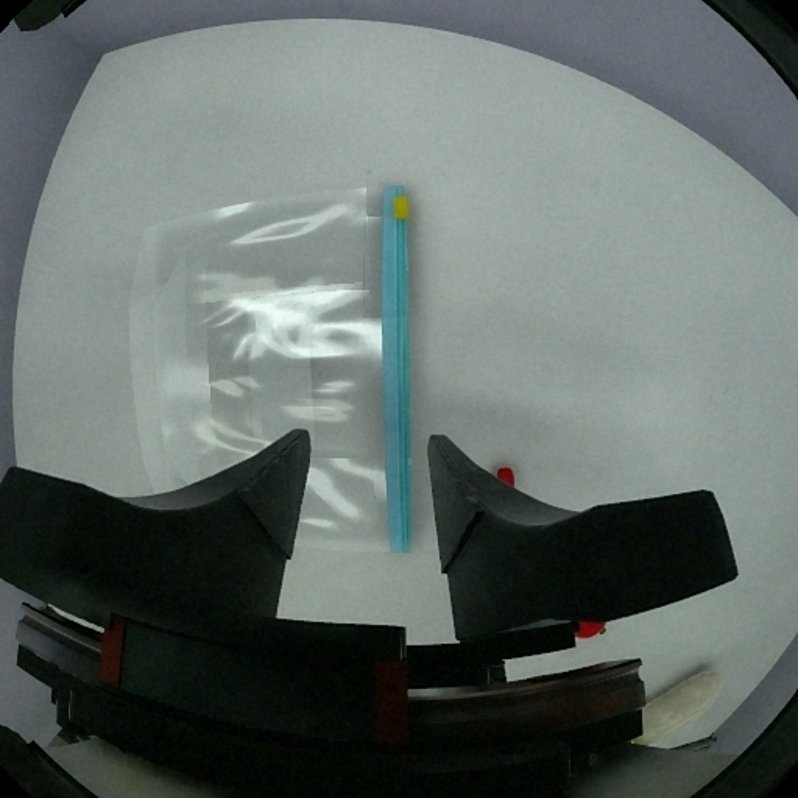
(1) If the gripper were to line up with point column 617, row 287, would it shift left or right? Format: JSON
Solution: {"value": "right"}
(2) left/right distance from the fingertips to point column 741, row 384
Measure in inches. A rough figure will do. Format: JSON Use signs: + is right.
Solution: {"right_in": 11}
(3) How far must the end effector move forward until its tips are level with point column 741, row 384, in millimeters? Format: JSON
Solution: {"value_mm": 58}
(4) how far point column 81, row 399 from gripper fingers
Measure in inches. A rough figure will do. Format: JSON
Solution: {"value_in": 11}
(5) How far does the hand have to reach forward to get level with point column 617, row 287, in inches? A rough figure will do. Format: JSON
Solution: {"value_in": 4}
